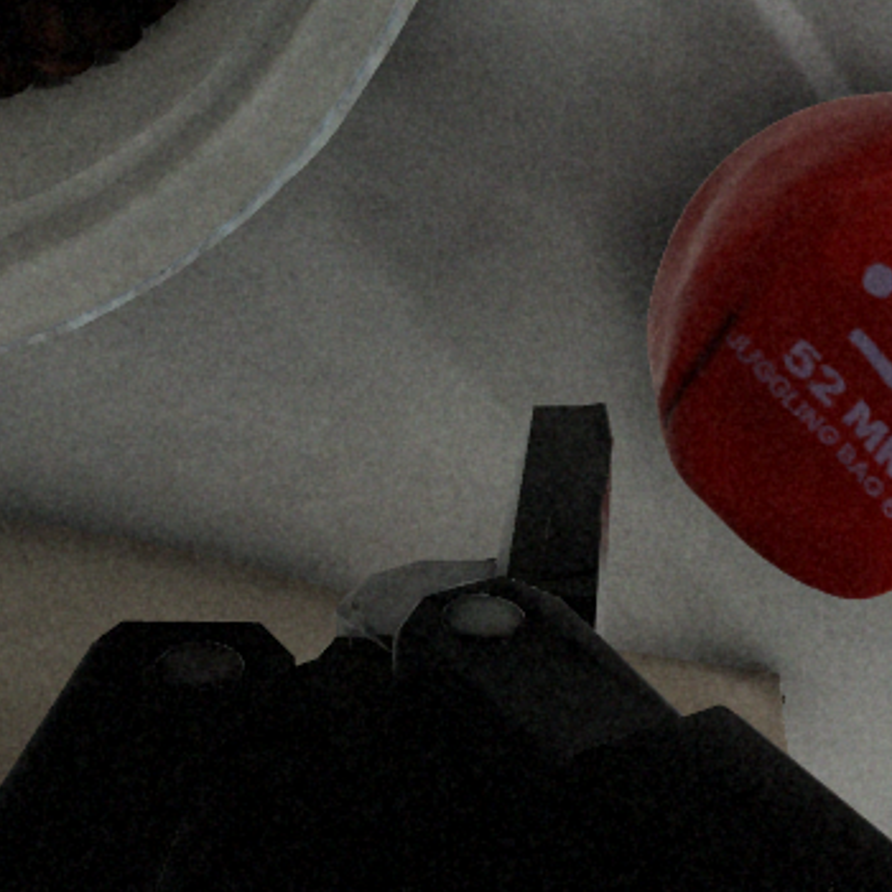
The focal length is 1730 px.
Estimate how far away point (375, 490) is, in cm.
24.9
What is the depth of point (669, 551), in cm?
25.2
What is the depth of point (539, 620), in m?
0.117
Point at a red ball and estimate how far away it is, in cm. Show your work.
Location: (844, 452)
Edges: (871, 94), (871, 598)
Size in the image = 598 - 94 = 504 px
Real size ≈ 5.9 cm
Depth = focal length × real size / size in the image = 1730 × 5.9 / 504 = 20.3 cm
